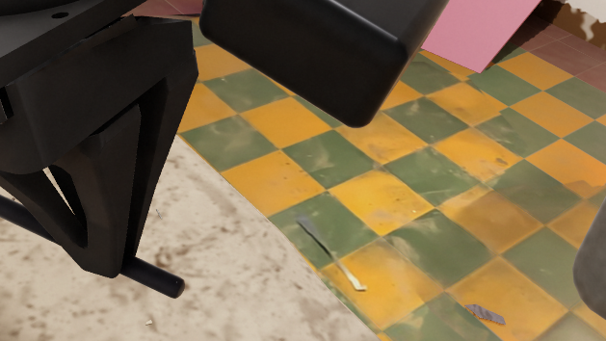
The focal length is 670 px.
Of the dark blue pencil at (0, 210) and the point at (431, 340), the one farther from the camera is the point at (431, 340).
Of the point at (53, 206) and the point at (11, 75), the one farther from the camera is the point at (53, 206).
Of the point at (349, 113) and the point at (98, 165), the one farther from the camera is the point at (98, 165).
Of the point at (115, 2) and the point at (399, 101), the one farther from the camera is the point at (399, 101).
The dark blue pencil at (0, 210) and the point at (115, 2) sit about 0.113 m from each other.
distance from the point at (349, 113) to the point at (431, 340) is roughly 1.360 m
